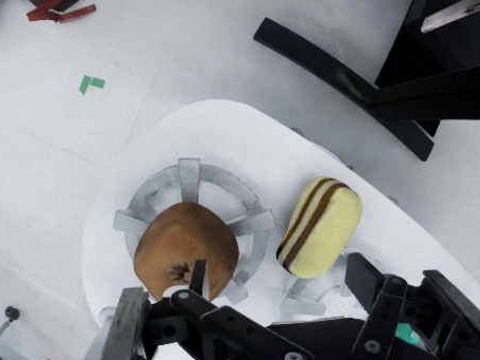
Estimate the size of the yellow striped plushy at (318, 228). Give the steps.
Real span: about 8.2 cm
Edge pixels: (295, 276), (342, 182)
Span in pixels = sqrt((342 - 295)^2 + (276 - 182)^2) = 105 px
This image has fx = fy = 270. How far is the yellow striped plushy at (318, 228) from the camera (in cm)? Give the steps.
Distance = focal length * real span / span in pixels = 270 * 8.2 / 105 = 21.1 cm
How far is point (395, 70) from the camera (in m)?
0.55
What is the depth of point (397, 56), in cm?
53.3
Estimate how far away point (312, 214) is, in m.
0.20
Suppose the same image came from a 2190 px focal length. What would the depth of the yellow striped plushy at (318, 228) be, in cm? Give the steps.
Distance = focal length * real span / span in pixels = 2190 * 8.2 / 105 = 171.0 cm
